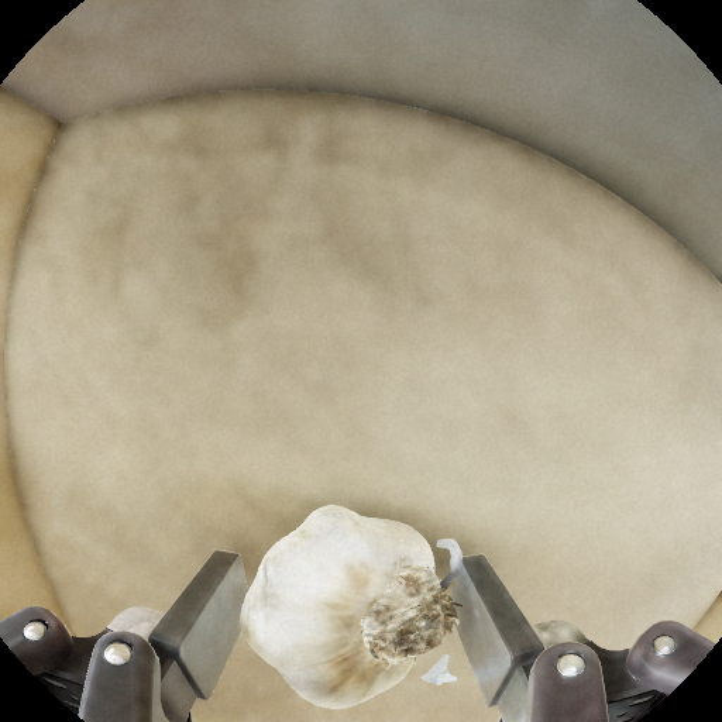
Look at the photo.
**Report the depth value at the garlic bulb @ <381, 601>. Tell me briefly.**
The camera sees the garlic bulb @ <381, 601> at a depth of 0.052 meters.

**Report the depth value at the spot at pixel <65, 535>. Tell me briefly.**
The camera sees the spot at pixel <65, 535> at a depth of 0.092 meters.

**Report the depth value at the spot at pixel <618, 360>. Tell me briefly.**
The camera sees the spot at pixel <618, 360> at a depth of 0.077 meters.

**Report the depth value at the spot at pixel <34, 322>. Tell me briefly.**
The camera sees the spot at pixel <34, 322> at a depth of 0.081 meters.

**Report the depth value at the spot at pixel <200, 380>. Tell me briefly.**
The camera sees the spot at pixel <200, 380> at a depth of 0.081 meters.

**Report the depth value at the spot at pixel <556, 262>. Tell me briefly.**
The camera sees the spot at pixel <556, 262> at a depth of 0.075 meters.

